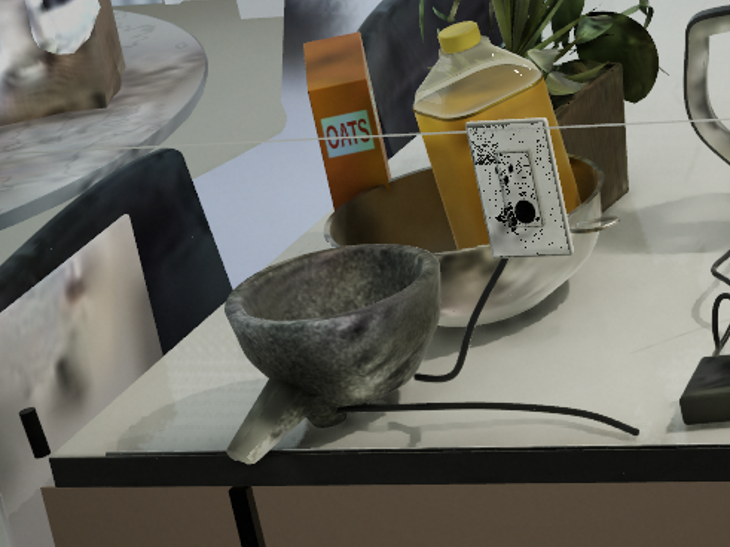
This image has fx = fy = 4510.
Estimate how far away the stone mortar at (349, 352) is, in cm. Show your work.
Actual size: about 16.2 cm
Edges: (245, 354), (424, 352)
Size in the image = sqrt((424 - 245)^2 + (354 - 352)^2) = 179 px
Distance from the camera = focal length * actual size / size in the image = 4510 * 16.2 / 179 = 408.2 cm
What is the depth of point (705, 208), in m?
4.45
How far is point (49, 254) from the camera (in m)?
4.64
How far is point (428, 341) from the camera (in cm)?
408.2
